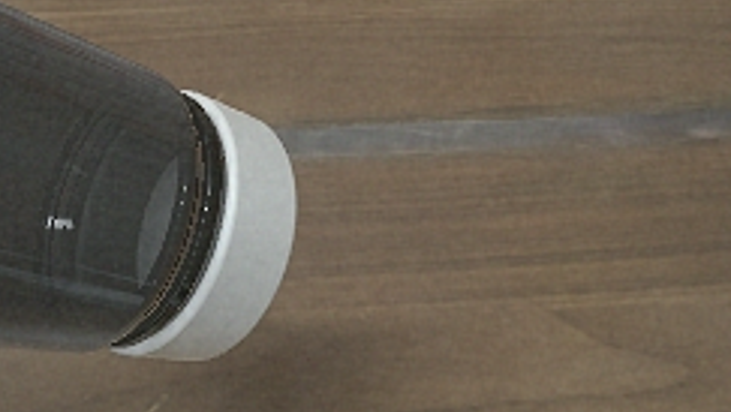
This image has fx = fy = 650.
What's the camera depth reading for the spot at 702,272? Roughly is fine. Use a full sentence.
The spot at 702,272 has a depth from the camera of 22 cm.
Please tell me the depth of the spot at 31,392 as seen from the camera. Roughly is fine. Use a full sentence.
The spot at 31,392 has a depth from the camera of 18 cm.
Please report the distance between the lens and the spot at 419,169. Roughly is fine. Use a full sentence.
The spot at 419,169 appears at a camera distance of 25 cm.
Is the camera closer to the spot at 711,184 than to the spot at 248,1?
yes
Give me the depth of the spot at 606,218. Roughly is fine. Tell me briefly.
The spot at 606,218 is at a depth of 24 cm.
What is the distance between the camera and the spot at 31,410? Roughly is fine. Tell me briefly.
The spot at 31,410 sits 18 cm from the camera.
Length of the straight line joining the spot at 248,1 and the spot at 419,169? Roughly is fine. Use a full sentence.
The direct distance between the spot at 248,1 and the spot at 419,169 works out to 14 cm.
